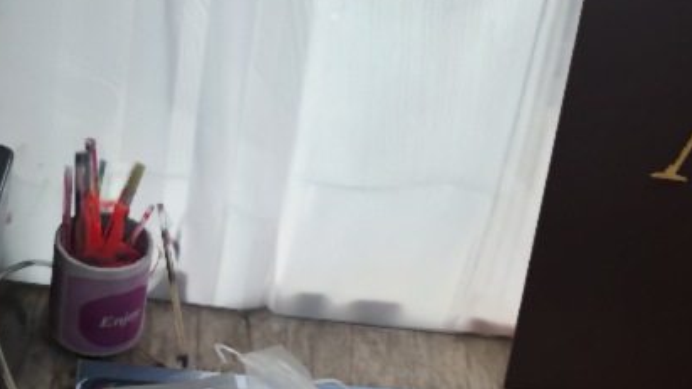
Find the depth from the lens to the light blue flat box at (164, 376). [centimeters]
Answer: 111.5
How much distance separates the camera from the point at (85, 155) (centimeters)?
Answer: 110.7
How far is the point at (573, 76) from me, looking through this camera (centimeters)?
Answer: 111.5
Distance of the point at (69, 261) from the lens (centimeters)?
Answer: 109.9
